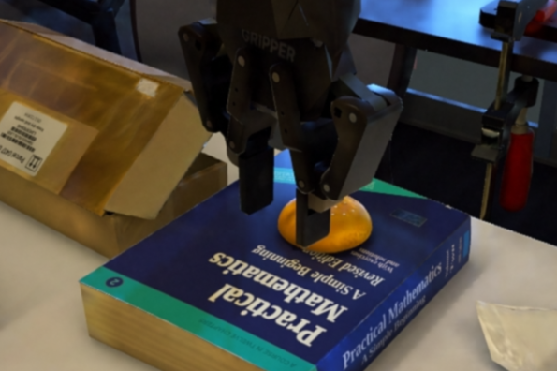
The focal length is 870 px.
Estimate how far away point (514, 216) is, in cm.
225.8
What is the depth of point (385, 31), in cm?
75.3
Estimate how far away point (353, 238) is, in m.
0.63
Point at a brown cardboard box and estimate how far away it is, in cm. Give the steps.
Position in the image: (9, 109)
Edges: (36, 220), (122, 56)
Span in the image = √((122 - 36)² + (220 - 56)²) = 185 px
Actual span ≈ 15.7 cm
Depth = focal length × actual span / span in the image = 870 × 15.7 / 185 = 73.8 cm
